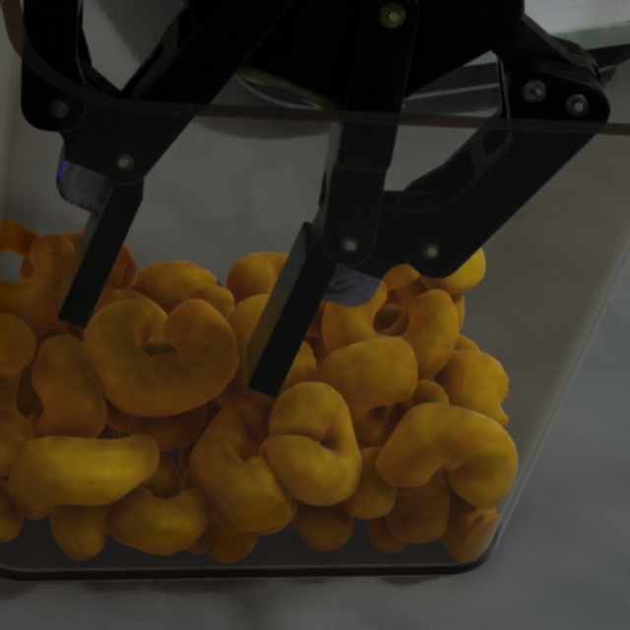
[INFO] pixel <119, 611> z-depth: 60.6 centimetres
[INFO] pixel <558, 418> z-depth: 69.6 centimetres
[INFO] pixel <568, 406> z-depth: 70.1 centimetres
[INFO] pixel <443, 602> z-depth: 63.3 centimetres
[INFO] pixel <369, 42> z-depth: 54.1 centimetres
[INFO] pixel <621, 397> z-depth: 70.9 centimetres
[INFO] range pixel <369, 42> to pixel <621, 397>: 20.2 centimetres
